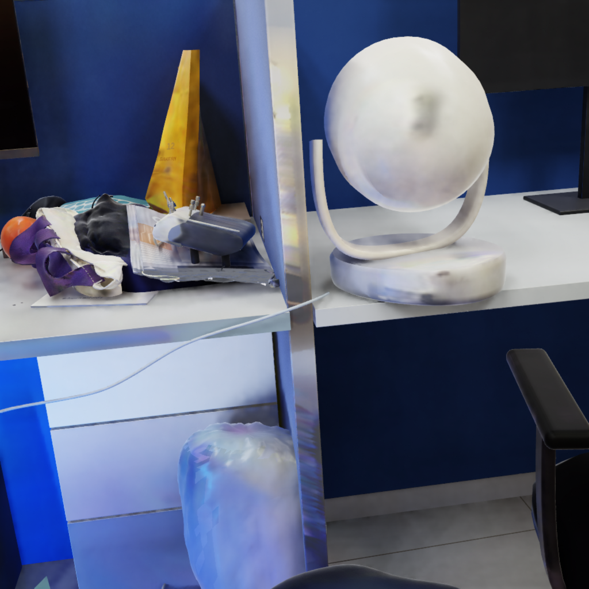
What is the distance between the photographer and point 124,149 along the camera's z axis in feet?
4.78

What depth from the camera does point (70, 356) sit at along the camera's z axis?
116.2cm

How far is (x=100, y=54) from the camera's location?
1.40 m

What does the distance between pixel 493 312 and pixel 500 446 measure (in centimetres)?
33.5

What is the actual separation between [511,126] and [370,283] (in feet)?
2.46

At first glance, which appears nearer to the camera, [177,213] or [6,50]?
[177,213]

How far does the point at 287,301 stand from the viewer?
0.96 metres

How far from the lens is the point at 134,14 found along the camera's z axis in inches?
54.61

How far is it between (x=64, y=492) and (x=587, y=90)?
45.63 inches

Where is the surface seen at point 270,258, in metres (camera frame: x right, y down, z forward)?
(-0.038, -0.056, 1.186)

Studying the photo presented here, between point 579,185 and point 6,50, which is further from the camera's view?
point 579,185

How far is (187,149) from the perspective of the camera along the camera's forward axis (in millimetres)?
1277

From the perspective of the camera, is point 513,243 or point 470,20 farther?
point 470,20

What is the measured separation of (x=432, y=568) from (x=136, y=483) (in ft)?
2.30

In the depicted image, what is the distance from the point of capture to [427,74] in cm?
86.3

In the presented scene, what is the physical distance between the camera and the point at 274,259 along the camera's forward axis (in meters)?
1.10

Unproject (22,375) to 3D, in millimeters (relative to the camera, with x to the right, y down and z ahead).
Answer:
(-559, 166, 1551)
